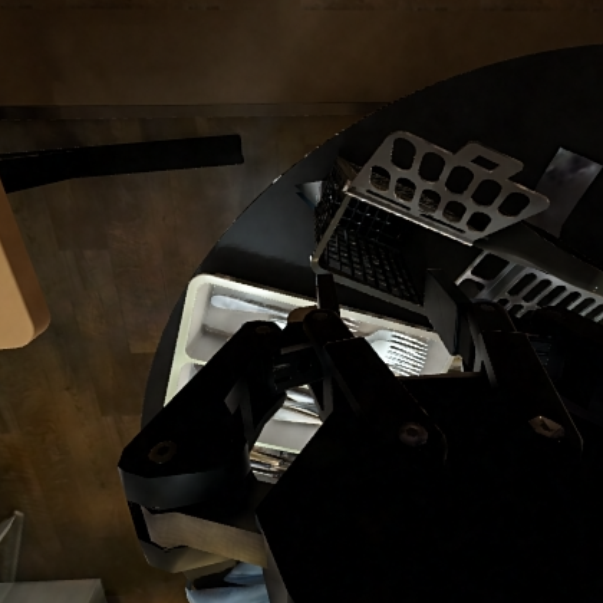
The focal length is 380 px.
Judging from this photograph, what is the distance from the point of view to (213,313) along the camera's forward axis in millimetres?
426

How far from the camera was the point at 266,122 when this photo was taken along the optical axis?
3.254ft

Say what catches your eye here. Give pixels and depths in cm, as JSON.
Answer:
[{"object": "grey basket", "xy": [447, 240], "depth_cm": 28.8}]

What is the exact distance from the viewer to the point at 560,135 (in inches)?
13.18

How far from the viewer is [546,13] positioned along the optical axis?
84.6 cm

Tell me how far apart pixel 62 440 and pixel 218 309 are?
4.666 ft

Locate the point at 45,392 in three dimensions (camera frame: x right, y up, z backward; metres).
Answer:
(-0.884, -0.302, -1.413)

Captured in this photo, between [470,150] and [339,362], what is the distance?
4.66 inches

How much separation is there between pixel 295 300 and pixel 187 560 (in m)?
0.291

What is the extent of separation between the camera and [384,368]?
90 mm

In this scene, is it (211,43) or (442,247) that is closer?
(442,247)

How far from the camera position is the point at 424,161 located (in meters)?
0.350

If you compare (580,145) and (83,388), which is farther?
(83,388)

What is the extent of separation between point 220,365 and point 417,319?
0.361 metres

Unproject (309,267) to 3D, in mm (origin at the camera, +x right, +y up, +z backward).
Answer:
(10, 39, -403)

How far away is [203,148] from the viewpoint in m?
1.010

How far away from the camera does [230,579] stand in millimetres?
622

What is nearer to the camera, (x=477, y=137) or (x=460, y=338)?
(x=460, y=338)
